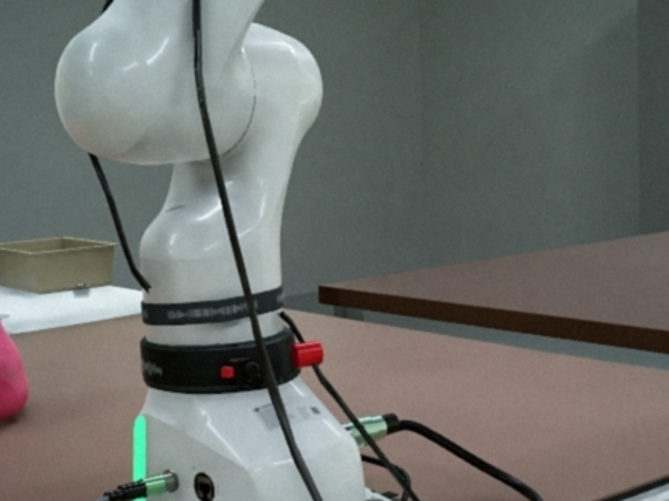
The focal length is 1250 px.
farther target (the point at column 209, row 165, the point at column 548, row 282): The point at column 548, row 282.
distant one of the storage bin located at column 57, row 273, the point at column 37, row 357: The storage bin located at column 57, row 273.
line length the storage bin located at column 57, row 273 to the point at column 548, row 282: 3.1 ft.
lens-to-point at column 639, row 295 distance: 6.8 ft.
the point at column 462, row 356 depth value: 5.4 ft.
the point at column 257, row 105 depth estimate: 3.2 ft.
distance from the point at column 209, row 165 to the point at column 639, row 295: 4.1 ft.
